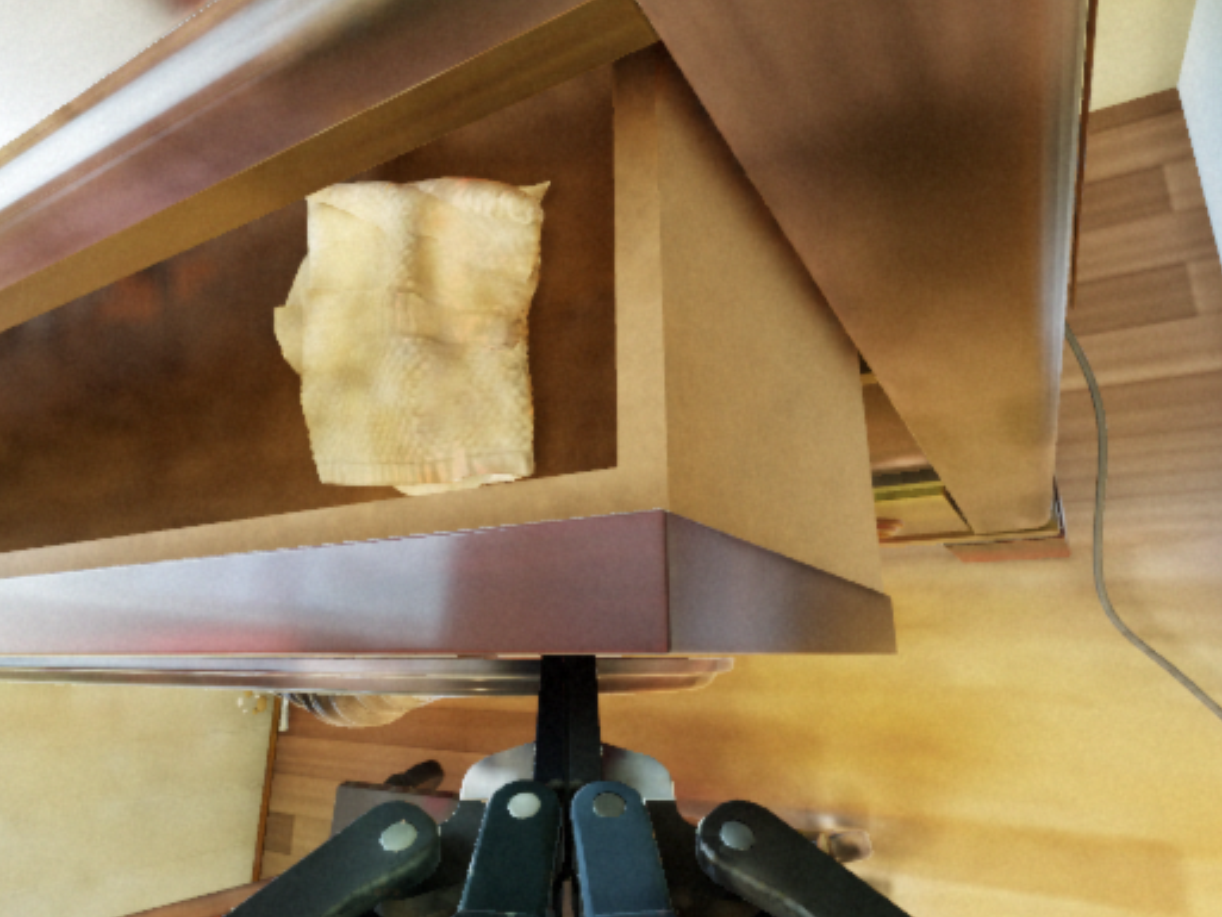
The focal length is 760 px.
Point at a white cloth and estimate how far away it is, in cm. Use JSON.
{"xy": [425, 272], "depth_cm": 33.3}
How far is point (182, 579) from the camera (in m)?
0.153
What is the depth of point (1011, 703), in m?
0.749
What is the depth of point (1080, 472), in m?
0.766
